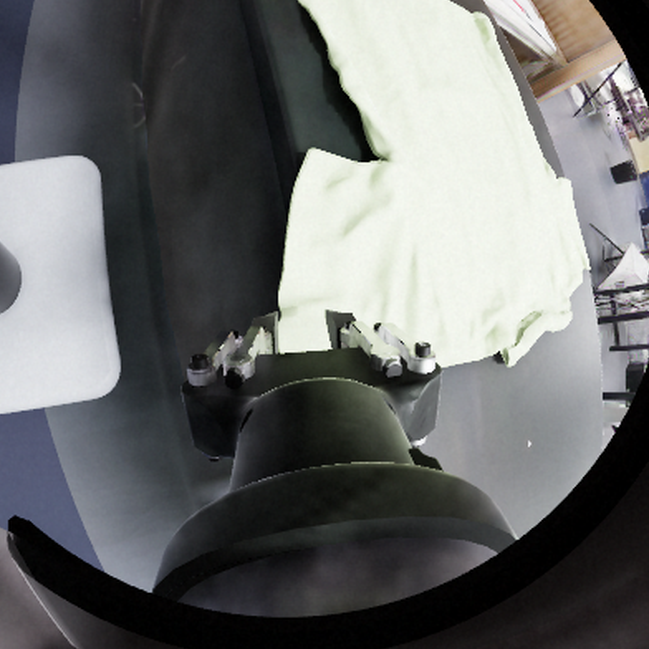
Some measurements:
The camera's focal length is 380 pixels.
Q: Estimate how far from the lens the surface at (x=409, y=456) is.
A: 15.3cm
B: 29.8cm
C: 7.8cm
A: C
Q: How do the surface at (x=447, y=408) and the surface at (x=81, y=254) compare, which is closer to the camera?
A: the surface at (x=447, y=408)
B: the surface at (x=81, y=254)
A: A
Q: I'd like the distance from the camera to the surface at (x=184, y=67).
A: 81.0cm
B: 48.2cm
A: B
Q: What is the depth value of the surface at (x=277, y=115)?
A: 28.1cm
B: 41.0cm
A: A
